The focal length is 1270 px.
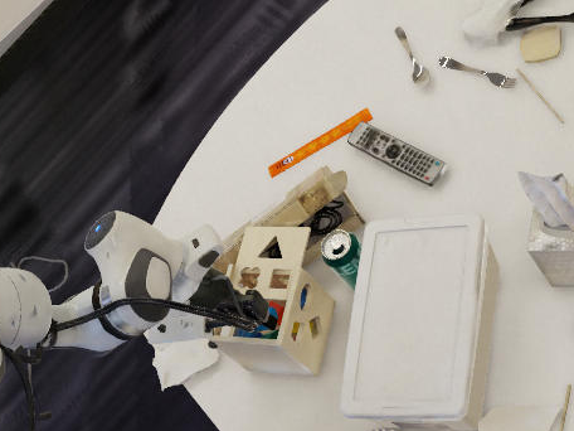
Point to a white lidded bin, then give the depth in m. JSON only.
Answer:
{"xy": [443, 424], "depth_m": 1.907}

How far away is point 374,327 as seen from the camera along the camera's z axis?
6.434ft

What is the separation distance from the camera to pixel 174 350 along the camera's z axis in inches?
88.92

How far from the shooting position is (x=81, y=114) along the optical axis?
12.471ft

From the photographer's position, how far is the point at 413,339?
1.92 m

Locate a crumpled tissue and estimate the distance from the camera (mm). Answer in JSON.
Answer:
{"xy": [494, 6], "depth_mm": 2255}

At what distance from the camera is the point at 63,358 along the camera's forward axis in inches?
133.40

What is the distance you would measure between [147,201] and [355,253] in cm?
153.6

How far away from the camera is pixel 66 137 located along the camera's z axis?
148.92 inches

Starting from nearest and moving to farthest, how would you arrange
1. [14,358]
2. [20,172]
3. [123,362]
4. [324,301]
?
[14,358]
[324,301]
[123,362]
[20,172]

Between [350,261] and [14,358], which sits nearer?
[14,358]

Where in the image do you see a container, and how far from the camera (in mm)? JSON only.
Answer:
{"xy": [419, 316], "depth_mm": 1932}

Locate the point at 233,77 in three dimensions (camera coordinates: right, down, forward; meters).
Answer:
(-0.151, -0.389, 3.585)

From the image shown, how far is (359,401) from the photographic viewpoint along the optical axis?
190.9 centimetres

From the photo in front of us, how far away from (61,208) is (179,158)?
39.6cm

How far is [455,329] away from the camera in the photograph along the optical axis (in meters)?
1.90

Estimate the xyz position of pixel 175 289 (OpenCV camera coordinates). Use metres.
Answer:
(-0.168, 0.111, 1.912)

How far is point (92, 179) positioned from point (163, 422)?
83.6 centimetres

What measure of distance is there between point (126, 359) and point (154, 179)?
53.8 centimetres

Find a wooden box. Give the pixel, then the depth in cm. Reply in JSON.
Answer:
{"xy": [241, 275], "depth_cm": 211.8}

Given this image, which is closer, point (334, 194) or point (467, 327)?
point (467, 327)

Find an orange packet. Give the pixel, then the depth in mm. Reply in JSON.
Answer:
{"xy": [298, 156], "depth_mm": 2345}
